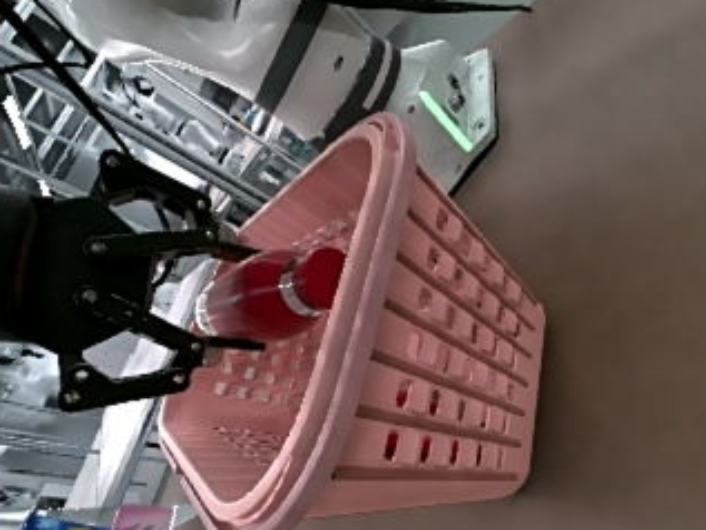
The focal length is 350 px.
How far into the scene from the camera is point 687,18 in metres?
0.270

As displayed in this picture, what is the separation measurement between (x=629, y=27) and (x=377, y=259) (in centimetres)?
34.0

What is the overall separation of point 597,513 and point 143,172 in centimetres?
30.8

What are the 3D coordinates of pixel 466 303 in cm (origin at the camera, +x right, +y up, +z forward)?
(5.8, -2.3, 17.5)

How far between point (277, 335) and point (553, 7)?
44.9 centimetres

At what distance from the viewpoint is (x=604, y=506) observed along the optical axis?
0.163m

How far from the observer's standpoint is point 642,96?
0.877 ft

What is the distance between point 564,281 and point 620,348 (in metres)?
0.060

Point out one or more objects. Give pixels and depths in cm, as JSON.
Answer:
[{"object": "pink plastic basket", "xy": [475, 317], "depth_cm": 17.9}]

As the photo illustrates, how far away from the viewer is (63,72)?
0.239m

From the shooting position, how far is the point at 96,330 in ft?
0.596

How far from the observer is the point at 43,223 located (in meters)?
0.180

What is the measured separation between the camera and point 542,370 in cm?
22.4

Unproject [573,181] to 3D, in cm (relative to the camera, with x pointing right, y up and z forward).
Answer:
(17.1, 5.9, 27.9)

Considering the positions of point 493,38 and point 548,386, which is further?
point 493,38

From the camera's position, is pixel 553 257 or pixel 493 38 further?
pixel 493 38

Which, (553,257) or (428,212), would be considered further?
(553,257)

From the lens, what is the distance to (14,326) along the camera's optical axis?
16.4 centimetres
